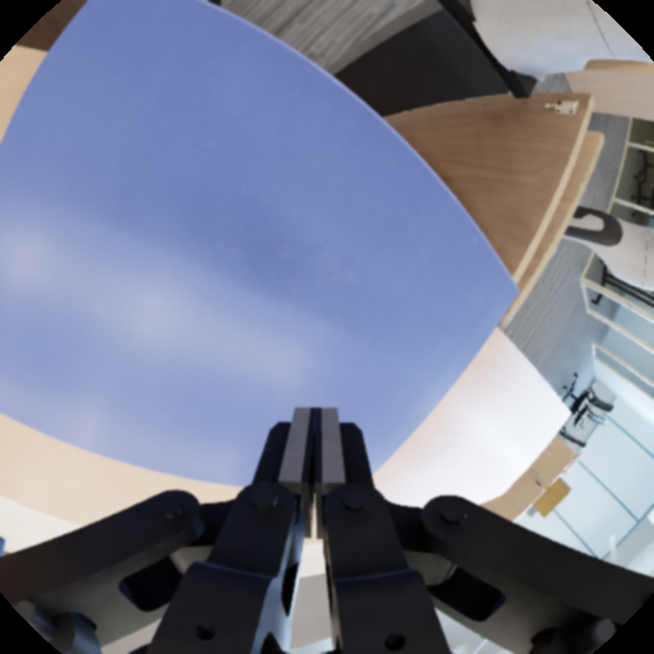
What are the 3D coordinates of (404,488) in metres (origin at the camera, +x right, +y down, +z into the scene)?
(0.115, 0.239, 0.374)

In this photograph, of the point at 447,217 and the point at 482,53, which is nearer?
the point at 447,217

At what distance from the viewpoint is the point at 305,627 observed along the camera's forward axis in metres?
0.636

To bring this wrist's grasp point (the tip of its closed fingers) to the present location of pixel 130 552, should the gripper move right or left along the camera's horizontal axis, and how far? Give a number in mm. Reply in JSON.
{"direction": "left", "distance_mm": 30}

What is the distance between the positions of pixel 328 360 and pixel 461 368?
118 millimetres

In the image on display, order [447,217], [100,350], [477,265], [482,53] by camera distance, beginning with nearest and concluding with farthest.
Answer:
[100,350] → [447,217] → [477,265] → [482,53]

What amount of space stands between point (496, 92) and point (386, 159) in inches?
13.21

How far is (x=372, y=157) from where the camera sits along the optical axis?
11.1cm

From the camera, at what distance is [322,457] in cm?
6.4

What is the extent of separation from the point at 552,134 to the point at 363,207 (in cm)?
40.3

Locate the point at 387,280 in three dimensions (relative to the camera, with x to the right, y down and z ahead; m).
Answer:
(0.031, -0.024, 0.144)

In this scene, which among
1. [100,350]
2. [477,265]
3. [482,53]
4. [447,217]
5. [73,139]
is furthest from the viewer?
[482,53]

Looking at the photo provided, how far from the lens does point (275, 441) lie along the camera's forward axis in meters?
0.077

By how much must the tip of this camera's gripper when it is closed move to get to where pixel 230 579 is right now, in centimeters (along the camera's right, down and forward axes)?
(-1.0, -0.3, -6.0)

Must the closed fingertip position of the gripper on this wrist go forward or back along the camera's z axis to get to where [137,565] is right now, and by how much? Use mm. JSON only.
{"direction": "back", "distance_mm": 57}

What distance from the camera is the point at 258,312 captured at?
0.416 feet

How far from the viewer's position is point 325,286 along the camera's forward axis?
0.133 meters

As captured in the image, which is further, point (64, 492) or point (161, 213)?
point (64, 492)

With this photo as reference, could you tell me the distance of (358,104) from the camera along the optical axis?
0.316ft

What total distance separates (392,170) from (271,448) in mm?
122

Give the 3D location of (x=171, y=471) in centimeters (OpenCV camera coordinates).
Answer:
(-10.1, 9.4, 15.4)

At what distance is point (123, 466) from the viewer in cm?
18.0

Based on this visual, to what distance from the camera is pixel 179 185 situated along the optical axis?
0.090m

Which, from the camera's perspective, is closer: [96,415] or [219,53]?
[219,53]

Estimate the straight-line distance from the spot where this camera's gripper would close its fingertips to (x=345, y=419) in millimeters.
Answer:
100

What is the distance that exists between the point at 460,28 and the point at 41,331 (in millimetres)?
455

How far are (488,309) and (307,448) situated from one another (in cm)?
17.6
